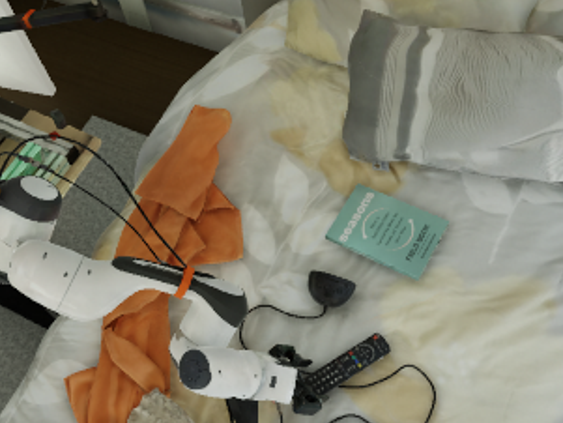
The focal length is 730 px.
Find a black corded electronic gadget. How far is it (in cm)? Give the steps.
Location: (333, 298)
Edge pixels: (306, 283), (350, 297)
Size in pixels = sqrt((350 - 306)^2 + (297 - 283)^2) = 46 px
Actual size ≈ 9.8 cm
Depth = focal length * actual size / size in pixels = 730 * 9.8 / 46 = 155.5 cm
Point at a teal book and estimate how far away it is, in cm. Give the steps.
Location: (399, 247)
Edge pixels: (342, 209), (433, 251)
Size in pixels = sqrt((433 - 342)^2 + (251 - 209)^2) = 100 px
Actual size ≈ 22.8 cm
Depth = focal length * actual size / size in pixels = 730 * 22.8 / 100 = 166.4 cm
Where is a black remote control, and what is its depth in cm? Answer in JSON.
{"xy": [365, 350], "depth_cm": 152.5}
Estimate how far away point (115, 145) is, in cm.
274.1
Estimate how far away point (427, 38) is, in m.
1.638
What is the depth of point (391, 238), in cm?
164.2
